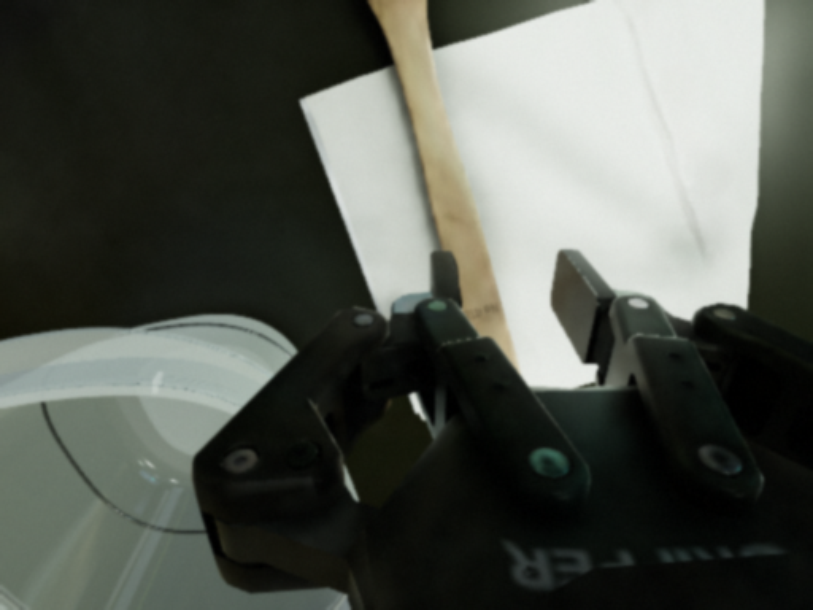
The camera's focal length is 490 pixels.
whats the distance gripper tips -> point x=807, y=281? 16.3 cm
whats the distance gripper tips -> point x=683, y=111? 10.0 cm
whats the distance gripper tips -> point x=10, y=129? 19.5 cm
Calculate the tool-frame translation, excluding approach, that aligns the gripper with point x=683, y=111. 7.5 cm to the right / 4.7 cm up
